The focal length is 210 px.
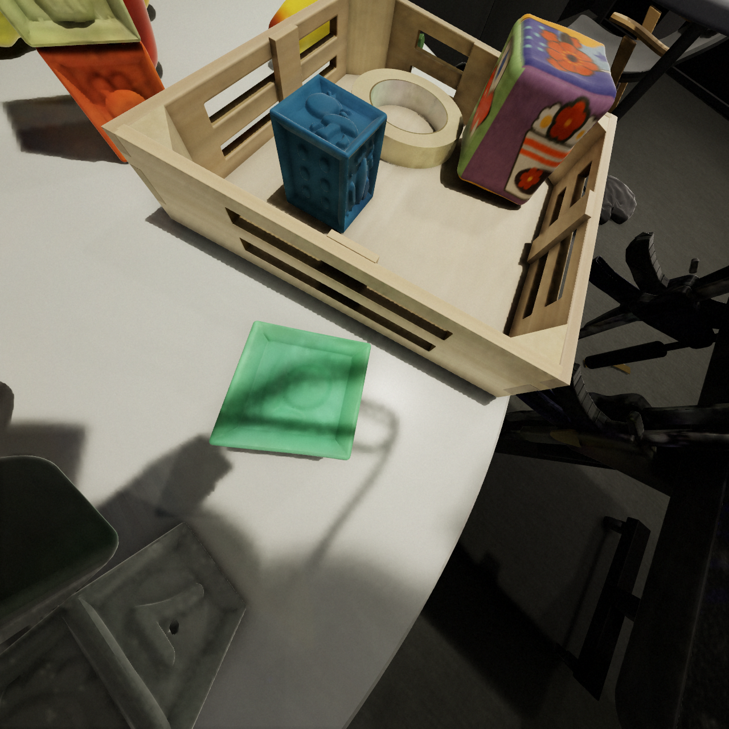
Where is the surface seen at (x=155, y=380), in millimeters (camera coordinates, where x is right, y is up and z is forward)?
(-126, -10, 129)

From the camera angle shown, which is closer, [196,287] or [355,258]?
[355,258]

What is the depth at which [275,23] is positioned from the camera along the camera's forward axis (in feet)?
0.66

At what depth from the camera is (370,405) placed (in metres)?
0.15

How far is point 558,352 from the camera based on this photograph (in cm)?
11.8

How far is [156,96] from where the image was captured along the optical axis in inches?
4.75

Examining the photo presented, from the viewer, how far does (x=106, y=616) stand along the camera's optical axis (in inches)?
2.71

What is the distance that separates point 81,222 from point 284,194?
0.459 feet

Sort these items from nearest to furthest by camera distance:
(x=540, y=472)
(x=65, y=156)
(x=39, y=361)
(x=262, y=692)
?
(x=262, y=692), (x=39, y=361), (x=65, y=156), (x=540, y=472)

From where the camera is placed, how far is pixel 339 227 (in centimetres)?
17.2

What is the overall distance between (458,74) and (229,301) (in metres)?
0.33

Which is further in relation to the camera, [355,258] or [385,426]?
[385,426]

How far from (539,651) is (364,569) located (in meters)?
1.25

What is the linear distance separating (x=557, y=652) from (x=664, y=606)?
3.849 ft

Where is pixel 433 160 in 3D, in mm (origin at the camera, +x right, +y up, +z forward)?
(67, 198, 208)

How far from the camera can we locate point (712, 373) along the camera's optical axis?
0.19 meters

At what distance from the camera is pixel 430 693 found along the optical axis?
2.201 ft
